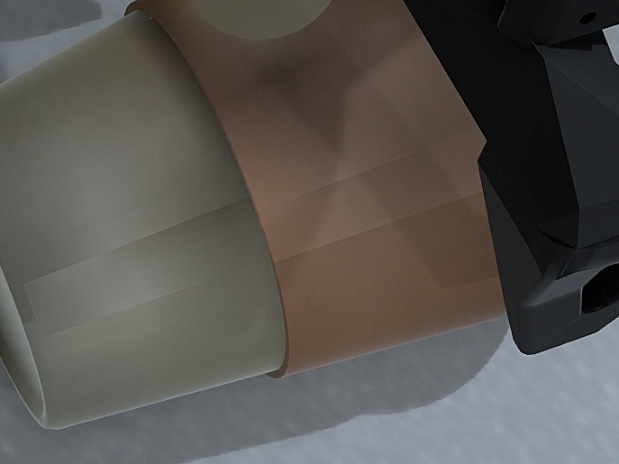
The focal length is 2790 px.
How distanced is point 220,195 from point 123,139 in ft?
0.058

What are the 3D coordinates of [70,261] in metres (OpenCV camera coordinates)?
(-0.037, 0.005, 0.436)

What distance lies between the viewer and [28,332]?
0.439 m

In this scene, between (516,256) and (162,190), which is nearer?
(516,256)

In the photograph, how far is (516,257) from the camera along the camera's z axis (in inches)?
14.99

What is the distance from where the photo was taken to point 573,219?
0.354m

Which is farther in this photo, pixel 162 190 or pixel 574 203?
pixel 162 190

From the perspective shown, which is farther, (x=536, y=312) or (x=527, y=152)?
(x=536, y=312)

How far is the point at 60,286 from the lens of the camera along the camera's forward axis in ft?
1.433

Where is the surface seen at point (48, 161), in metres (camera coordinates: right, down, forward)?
(-0.041, -0.011, 0.439)

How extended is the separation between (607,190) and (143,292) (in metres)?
0.109

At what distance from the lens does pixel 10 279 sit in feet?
1.430

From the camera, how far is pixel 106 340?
1.451 ft

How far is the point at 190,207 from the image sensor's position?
43.8cm

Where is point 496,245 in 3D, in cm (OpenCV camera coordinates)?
(2.7, 0.2, 39.6)

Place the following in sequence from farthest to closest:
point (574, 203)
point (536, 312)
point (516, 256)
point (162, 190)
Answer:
point (162, 190) → point (536, 312) → point (516, 256) → point (574, 203)

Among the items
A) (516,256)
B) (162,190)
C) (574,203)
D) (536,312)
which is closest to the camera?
(574,203)

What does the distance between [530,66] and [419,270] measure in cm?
9.7

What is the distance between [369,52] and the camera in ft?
1.446

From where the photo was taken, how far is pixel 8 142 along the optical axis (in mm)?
442

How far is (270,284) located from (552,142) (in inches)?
3.90

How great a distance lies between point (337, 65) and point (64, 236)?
5.1cm
